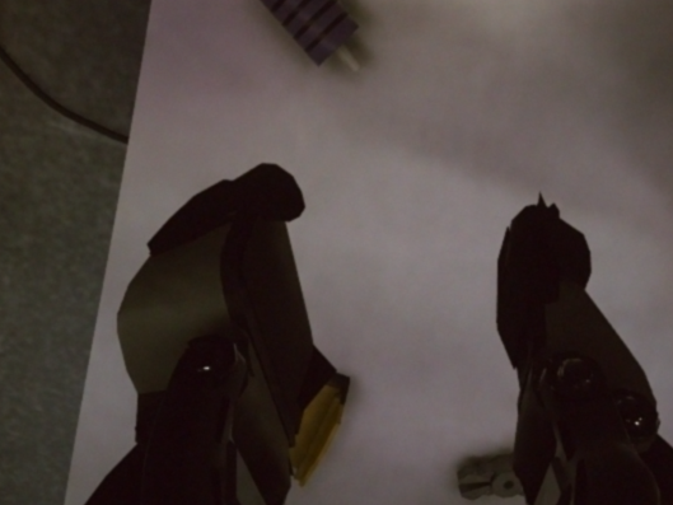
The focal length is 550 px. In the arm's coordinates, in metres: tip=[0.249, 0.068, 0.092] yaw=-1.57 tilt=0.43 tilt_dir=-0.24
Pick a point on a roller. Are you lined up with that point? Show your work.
Roller: pixel (308, 17)
Where the gripper would land: (373, 146)
Offset right in the image ≈ -0.023 m
Offset up in the image ≈ 0.052 m
Image right, in the arm's axes = (cos(yaw), sin(yaw)) = (cos(-1.57), sin(-1.57)) = (0.001, -1.000)
Image up, in the arm's axes = (-sin(yaw), cos(yaw)) = (1.000, 0.001)
Move = offset right × image right + offset up × image up = -0.023 × (0.001, -1.000) + 0.052 × (1.000, 0.001) = (0.052, 0.023) m
Goal = tip + move = (0.249, 0.068) + (0.052, 0.023) = (0.301, 0.091) m
Length of the move = √(0.052² + 0.023²) = 0.057 m
Lined up (within 0.02 m)? 0.057 ≥ 0.02, so no
